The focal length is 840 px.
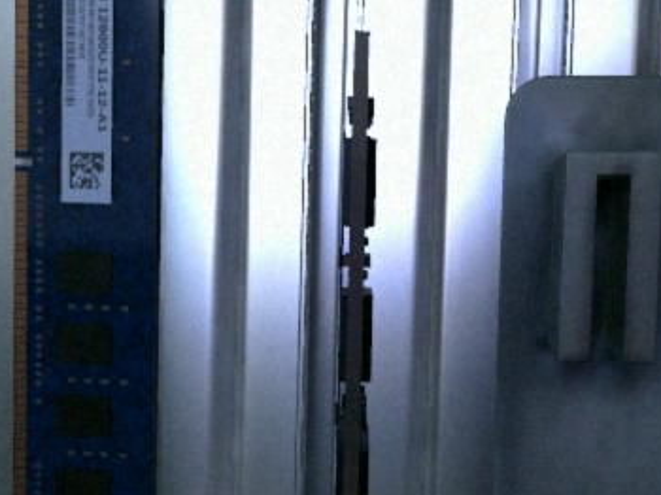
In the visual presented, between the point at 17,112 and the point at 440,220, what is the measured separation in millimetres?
88

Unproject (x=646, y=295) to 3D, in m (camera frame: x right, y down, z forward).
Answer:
(0.049, 0.008, 0.128)

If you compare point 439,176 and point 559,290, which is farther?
point 439,176

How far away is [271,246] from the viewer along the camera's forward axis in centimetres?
17.0

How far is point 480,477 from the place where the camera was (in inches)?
6.48

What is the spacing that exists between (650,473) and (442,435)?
4.0cm

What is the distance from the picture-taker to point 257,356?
6.75 inches

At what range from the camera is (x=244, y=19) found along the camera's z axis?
17.0 centimetres

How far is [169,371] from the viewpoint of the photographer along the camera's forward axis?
175mm

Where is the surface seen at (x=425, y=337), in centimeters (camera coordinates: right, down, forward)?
(1.9, 1.8, 16.7)

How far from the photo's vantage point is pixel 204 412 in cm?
17.4

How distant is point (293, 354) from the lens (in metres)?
0.170

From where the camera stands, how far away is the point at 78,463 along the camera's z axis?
0.576 ft

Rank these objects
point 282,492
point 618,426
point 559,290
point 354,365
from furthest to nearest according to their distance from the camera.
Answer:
point 282,492, point 618,426, point 559,290, point 354,365

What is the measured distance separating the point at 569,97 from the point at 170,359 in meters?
0.094

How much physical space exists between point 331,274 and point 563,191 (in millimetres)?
64

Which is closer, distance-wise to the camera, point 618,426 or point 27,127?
point 618,426
